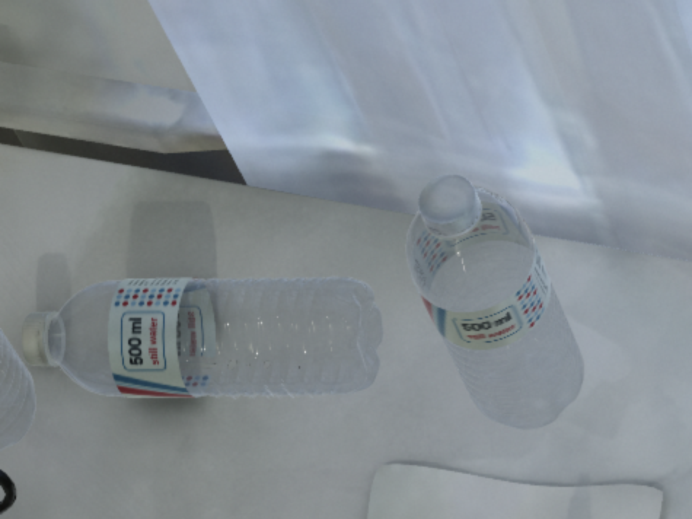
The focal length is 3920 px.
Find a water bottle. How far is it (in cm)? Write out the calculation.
Pixel: (120, 333)
Opposite edges: (44, 341), (383, 336)
Span in the image = sqrt((383 - 44)**2 + (341 - 336)**2) = 339 px
Actual span ~ 18.3 cm
Distance from the camera = focal length * actual span / span in the image = 3920 * 18.3 / 339 = 211.6 cm
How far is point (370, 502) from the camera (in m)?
2.073
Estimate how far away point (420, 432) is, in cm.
209.0
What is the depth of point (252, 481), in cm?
209.8
